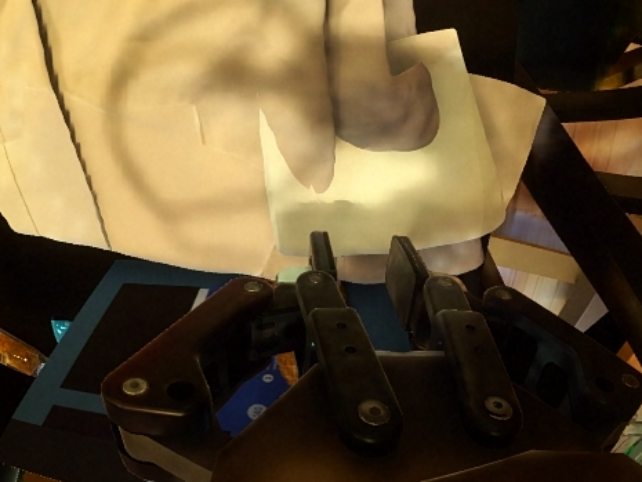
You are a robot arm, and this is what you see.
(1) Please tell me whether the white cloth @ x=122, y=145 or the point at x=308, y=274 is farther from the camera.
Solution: That would be the white cloth @ x=122, y=145.
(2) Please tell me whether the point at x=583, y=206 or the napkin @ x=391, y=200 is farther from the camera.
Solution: That would be the point at x=583, y=206.
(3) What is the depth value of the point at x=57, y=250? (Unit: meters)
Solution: Looks like 0.287m.
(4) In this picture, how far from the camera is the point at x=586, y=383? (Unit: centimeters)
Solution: It's roughly 9.0cm from the lens.
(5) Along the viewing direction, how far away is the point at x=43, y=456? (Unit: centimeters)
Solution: Roughly 14.9cm.
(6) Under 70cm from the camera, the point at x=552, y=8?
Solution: yes
